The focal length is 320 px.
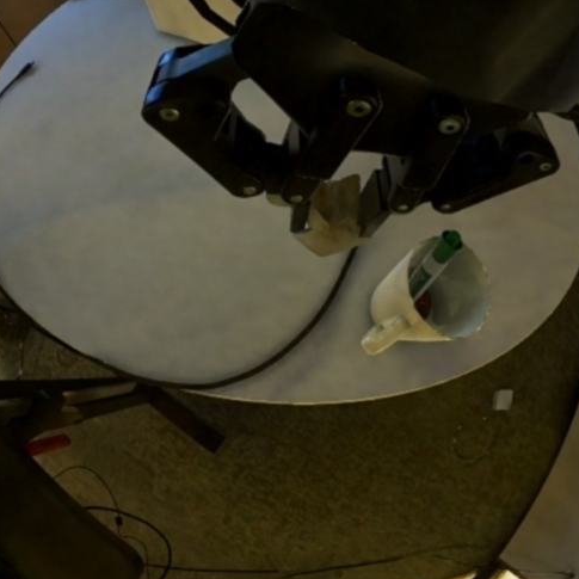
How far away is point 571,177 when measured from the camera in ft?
1.392

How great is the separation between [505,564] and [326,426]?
1.153 meters

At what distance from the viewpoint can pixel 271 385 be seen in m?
0.295

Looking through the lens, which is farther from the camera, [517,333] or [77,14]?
[77,14]

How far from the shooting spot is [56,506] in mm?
162

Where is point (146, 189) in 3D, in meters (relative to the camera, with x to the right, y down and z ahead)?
(-0.165, -0.121, 0.334)

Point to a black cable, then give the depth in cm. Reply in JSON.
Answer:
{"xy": [305, 333], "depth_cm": 29.9}

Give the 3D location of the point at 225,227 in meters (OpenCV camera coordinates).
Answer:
(-0.068, -0.067, 0.329)

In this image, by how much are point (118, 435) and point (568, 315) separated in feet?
6.762

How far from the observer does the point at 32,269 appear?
0.984 ft

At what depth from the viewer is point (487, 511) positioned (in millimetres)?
922

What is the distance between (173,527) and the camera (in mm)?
829

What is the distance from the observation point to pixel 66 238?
1.025 feet

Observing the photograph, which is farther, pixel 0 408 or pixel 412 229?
pixel 412 229

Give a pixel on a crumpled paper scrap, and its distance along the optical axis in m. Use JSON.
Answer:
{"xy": [339, 227], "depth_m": 0.159}

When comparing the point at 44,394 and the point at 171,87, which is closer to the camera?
the point at 171,87

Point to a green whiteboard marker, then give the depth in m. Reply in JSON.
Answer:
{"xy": [419, 281], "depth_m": 0.257}

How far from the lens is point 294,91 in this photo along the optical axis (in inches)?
2.75

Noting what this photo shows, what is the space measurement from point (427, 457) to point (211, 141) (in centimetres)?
121.4

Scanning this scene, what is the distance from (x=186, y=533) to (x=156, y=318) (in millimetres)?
994
